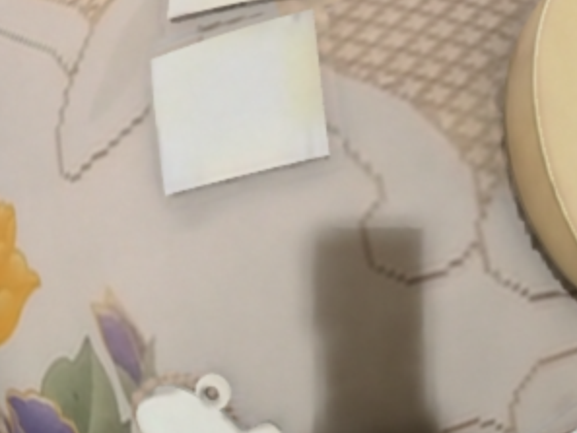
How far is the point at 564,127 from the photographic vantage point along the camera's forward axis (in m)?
0.079

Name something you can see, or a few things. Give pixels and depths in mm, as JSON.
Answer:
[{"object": "masking tape roll", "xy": [562, 74], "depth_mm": 79}, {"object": "small white square", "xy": [271, 109], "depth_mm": 114}]

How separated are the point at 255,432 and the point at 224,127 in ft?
0.251

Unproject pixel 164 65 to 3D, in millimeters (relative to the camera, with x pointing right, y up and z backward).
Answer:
(-34, 40, -121)

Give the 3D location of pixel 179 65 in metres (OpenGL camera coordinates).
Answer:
(-0.030, 0.040, -0.120)

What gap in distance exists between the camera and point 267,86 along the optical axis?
11.5 centimetres

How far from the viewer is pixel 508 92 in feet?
0.329

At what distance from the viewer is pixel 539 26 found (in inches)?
3.18

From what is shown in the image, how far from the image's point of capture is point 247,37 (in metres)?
0.117

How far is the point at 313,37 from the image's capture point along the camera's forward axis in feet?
0.372

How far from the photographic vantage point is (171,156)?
11.9cm

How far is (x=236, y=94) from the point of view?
11.6 centimetres
